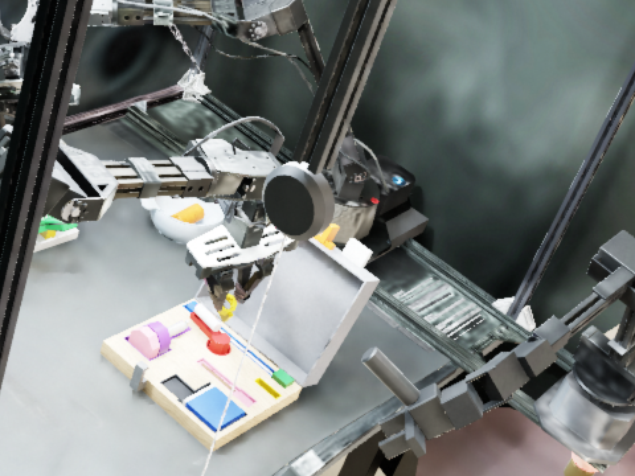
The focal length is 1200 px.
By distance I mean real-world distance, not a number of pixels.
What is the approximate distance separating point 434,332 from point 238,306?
318 millimetres

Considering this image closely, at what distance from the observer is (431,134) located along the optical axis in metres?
2.027

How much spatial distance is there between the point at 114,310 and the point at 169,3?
0.436 meters

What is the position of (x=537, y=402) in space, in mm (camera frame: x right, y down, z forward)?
(325, 243, 1772)

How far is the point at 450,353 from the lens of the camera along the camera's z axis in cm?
183.7

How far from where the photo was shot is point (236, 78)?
218.9 centimetres

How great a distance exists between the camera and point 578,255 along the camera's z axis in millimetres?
1895

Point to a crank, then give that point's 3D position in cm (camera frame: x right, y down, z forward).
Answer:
[216, 340], at (-13.8, 14.0, 163.7)

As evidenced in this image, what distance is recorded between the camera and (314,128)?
2.390ft

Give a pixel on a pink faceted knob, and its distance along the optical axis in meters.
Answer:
(150,347), 1.580 meters

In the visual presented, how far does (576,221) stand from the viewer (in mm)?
1878

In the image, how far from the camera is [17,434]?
1443 mm

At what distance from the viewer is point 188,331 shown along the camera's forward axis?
5.442 feet

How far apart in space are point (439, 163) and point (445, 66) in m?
0.163

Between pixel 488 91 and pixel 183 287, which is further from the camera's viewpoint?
pixel 488 91

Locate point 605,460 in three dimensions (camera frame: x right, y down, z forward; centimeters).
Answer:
(41.0, 31.8, 171.4)

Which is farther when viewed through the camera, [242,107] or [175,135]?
[242,107]

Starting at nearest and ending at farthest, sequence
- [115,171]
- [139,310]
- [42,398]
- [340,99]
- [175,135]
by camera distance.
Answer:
1. [340,99]
2. [115,171]
3. [42,398]
4. [139,310]
5. [175,135]

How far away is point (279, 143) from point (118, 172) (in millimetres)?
243
